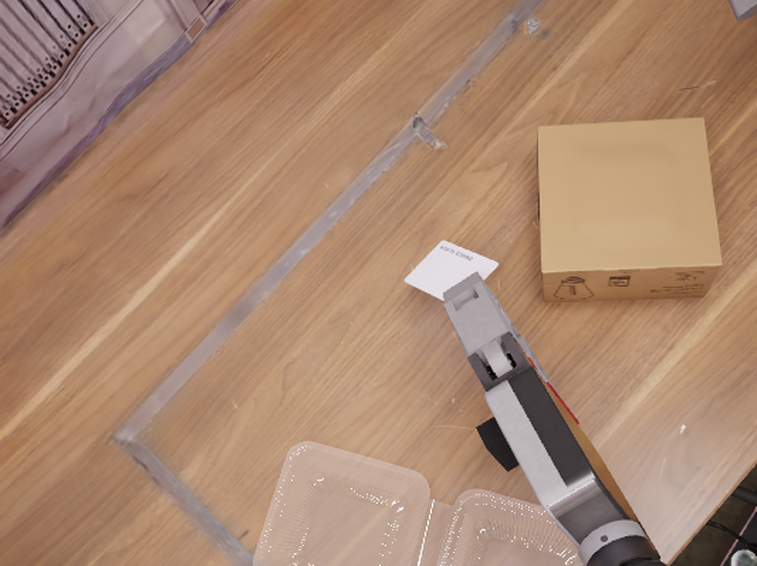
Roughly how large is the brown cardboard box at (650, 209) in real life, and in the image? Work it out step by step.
Physical size ≈ 15.7 cm
Opposite edges: (538, 215), (715, 206)
Apparent size = √((715 − 538)² + (215 − 206)²) = 177 px
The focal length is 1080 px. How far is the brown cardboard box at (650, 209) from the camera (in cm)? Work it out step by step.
Distance = focal length × physical size ÷ apparent size = 1080 × 15.7 ÷ 177 = 95.8 cm
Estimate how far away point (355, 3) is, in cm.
123.2
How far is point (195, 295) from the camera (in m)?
1.136
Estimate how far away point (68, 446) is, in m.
1.100
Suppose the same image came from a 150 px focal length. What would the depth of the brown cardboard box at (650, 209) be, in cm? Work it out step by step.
Distance = focal length × physical size ÷ apparent size = 150 × 15.7 ÷ 177 = 13.3 cm
